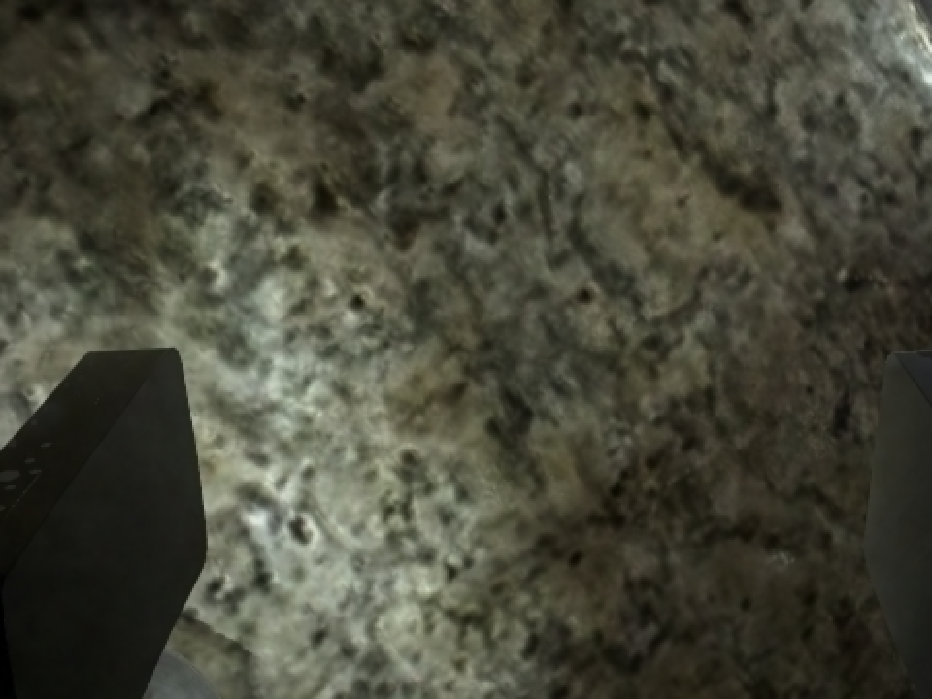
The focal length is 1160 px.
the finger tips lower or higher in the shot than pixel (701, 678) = higher
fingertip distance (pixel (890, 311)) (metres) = 0.29
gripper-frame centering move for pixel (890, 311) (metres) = right 0.12, then down 0.08
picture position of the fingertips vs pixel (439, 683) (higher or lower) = higher
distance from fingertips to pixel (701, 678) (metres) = 0.25
